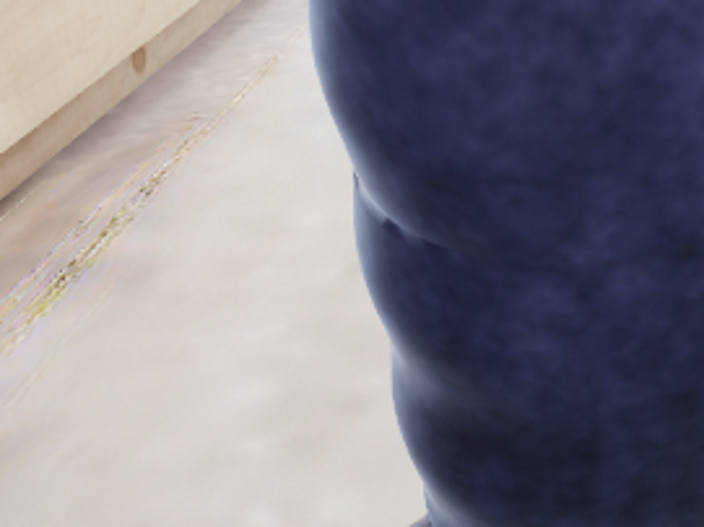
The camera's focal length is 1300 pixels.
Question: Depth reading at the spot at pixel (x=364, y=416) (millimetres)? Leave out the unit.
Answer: 417

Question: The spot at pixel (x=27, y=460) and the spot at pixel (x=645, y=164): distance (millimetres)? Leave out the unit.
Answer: 335

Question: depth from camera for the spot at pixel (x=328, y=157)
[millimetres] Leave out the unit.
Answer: 647

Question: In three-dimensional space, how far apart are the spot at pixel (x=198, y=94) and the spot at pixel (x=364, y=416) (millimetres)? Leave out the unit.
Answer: 373

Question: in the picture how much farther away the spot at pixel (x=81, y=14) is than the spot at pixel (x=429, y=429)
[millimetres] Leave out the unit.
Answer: 539

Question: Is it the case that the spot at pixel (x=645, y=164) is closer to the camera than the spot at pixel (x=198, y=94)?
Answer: Yes.

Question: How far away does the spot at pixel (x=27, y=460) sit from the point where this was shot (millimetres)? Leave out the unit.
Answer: 406

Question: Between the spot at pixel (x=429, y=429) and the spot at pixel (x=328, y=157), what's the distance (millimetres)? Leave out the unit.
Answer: 520

